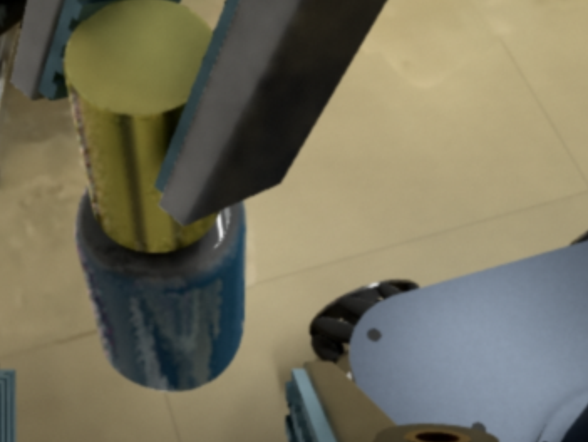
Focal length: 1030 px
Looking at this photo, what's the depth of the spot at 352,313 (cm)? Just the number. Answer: 112.0
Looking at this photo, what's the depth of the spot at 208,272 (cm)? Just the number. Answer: 16.2
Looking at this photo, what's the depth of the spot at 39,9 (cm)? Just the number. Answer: 13.7
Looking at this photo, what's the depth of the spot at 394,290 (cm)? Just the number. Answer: 112.6
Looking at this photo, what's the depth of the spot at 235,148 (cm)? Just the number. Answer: 12.9
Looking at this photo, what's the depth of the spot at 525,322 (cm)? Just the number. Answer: 98.2
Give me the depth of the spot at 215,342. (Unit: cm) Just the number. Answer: 18.3
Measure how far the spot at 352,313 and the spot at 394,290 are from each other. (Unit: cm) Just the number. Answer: 5.2
